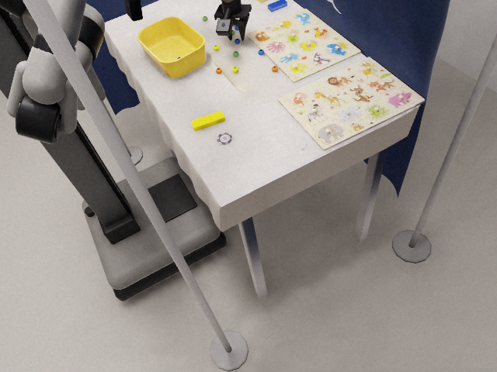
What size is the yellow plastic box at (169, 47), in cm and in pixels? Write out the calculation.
Real size ≈ 17.9 cm
Endpoints: (149, 59), (198, 32)
Size in pixels = √((198 - 149)² + (59 - 32)²) = 56 px
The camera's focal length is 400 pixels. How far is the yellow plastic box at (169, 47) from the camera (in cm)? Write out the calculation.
Depth = focal length · real size / size in pixels = 400 · 17.9 / 56 = 127.9 cm
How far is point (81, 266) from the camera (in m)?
1.786
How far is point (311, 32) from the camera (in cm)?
126.3
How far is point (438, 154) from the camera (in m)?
1.795
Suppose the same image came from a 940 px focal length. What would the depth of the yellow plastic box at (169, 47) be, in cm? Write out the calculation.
Depth = focal length · real size / size in pixels = 940 · 17.9 / 56 = 300.5 cm
